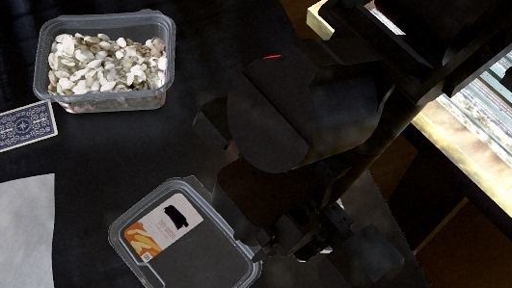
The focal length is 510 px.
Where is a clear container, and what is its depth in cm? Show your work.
Location: (112, 25)
Opposite edges: (35, 65), (174, 57)
Apparent size = √((174 − 35)² + (65 − 57)²) = 139 px
Actual size ≈ 18.4 cm
Distance = focal length × actual size / apparent size = 510 × 18.4 / 139 = 67.5 cm
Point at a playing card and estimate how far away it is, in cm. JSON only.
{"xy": [6, 134], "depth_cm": 69.9}
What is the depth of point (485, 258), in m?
1.341
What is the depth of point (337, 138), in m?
0.251
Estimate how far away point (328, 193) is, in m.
0.331
